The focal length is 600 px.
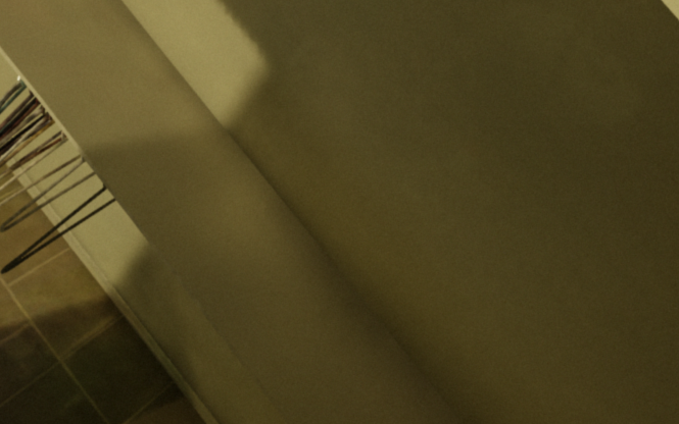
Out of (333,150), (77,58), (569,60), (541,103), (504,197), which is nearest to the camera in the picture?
(569,60)

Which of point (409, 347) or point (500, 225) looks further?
point (409, 347)

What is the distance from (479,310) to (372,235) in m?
0.229

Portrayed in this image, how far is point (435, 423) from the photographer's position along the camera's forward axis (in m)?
1.219

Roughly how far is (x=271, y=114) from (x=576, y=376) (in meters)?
0.688

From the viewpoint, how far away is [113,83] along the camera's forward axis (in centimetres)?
116.1

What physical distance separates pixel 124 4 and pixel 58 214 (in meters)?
1.191

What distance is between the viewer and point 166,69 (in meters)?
1.232

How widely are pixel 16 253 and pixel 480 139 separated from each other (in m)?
1.886

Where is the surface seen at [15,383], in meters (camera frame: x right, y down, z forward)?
(-1.082, 0.574, 1.989)

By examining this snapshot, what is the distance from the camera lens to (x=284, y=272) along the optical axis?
1.184 metres

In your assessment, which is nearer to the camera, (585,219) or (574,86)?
(574,86)

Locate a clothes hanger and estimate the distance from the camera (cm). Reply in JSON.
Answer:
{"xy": [7, 221], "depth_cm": 115.5}

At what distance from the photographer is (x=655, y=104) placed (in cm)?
69.8

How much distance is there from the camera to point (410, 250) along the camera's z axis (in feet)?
3.542

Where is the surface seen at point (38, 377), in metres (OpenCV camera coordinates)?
(-1.025, 0.563, 2.028)

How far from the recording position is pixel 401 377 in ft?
4.008

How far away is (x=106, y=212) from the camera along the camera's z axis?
1877mm
